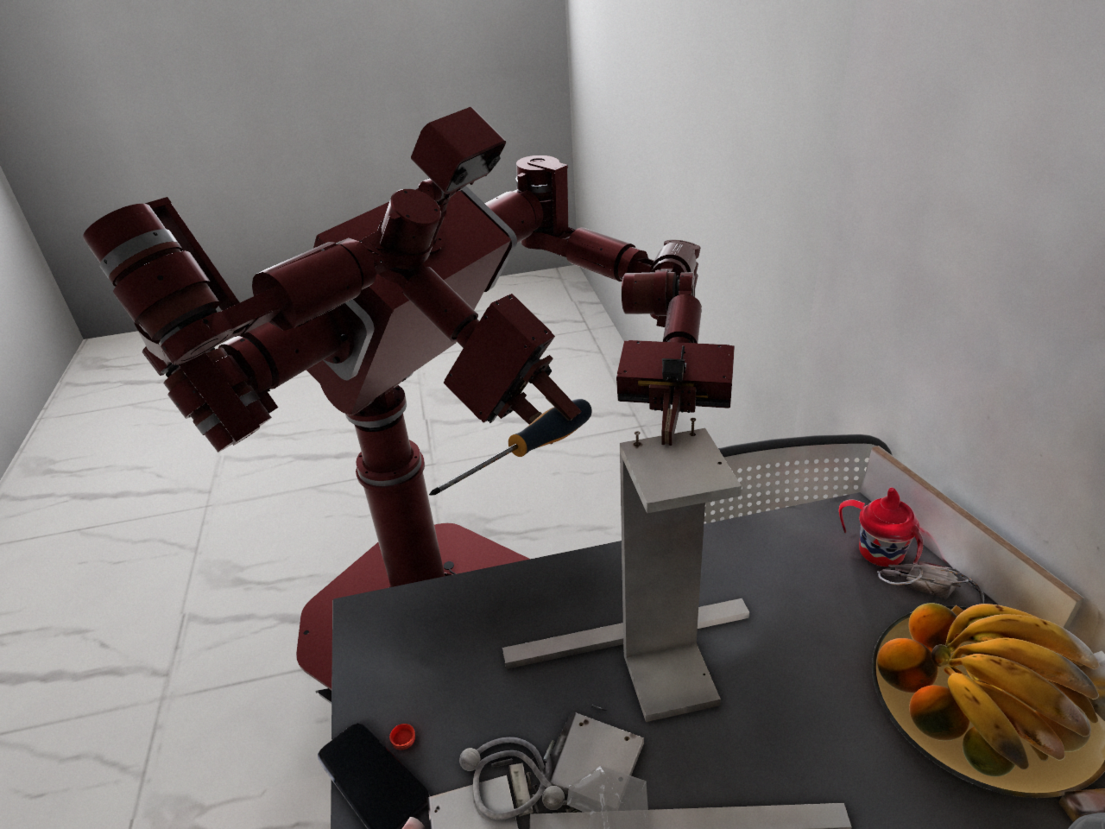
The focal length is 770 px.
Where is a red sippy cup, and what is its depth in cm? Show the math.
Position in the image: (887, 553)
Endpoints: (860, 529), (904, 555)
Apparent size = √((904 - 860)² + (555 - 529)²) = 51 px
True size ≈ 7.9 cm
Depth = focal length · true size / apparent size = 770 · 7.9 / 51 = 119.3 cm
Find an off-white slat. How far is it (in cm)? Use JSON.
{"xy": [604, 635], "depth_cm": 117.2}
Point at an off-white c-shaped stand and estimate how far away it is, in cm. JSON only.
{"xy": [660, 499], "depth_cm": 83.7}
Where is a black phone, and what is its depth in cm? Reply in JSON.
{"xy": [366, 768], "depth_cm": 102.7}
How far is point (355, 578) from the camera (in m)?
2.02
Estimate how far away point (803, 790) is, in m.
0.97
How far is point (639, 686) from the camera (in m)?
1.09
